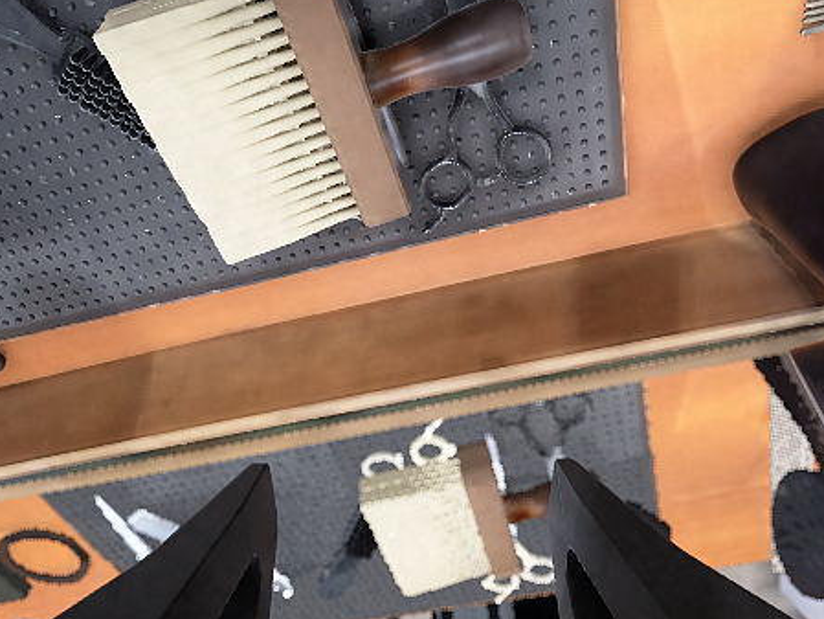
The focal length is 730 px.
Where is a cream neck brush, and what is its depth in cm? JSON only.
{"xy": [202, 70], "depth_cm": 26.3}
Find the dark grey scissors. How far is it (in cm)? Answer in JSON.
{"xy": [496, 112], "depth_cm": 31.7}
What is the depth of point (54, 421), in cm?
40.8
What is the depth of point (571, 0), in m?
0.291
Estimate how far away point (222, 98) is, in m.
0.271
